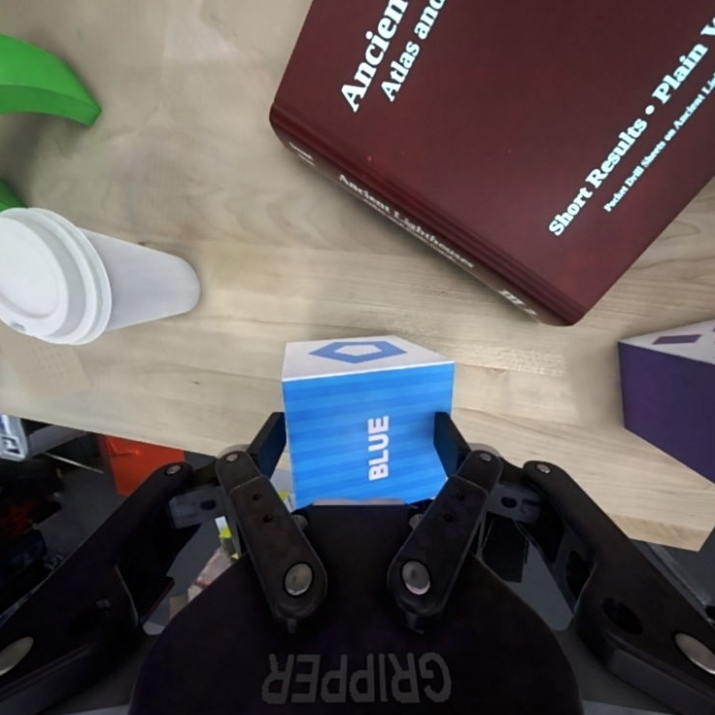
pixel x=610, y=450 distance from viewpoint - 21 cm.
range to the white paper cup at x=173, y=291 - 21 cm.
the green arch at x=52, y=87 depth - 19 cm.
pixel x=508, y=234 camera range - 15 cm.
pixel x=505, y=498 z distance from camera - 9 cm.
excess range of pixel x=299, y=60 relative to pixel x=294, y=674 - 10 cm.
